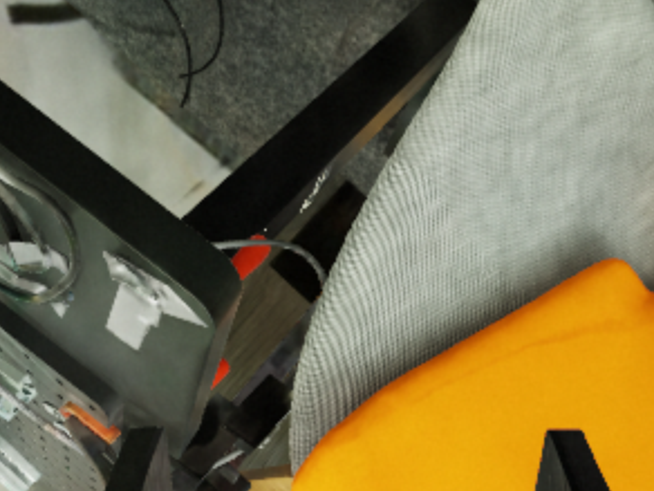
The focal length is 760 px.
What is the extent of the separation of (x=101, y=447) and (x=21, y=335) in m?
0.083

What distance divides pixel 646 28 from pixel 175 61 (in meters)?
1.156

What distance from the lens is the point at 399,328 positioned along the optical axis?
14.47 inches

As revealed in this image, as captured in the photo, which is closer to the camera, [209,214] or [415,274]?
[415,274]

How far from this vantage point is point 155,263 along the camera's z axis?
1.026 ft

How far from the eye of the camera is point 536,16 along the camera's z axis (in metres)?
0.419

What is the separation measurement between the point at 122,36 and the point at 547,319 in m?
1.336

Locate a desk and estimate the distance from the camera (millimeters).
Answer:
[146,303], 339 millimeters

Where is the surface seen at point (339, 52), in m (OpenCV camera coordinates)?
(0.020, -0.308, 1.238)

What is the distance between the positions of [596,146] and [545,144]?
0.115 feet

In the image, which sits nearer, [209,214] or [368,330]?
[368,330]

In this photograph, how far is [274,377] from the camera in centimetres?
51.5

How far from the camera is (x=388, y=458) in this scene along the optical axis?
33.3 cm

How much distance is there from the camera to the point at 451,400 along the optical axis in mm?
351

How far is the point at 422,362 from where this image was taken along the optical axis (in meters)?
0.370

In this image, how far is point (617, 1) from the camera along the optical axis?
0.445 metres

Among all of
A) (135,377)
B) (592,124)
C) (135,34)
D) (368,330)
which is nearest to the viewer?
(368,330)

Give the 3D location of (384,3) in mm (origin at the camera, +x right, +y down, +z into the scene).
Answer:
(84, -354, 1132)
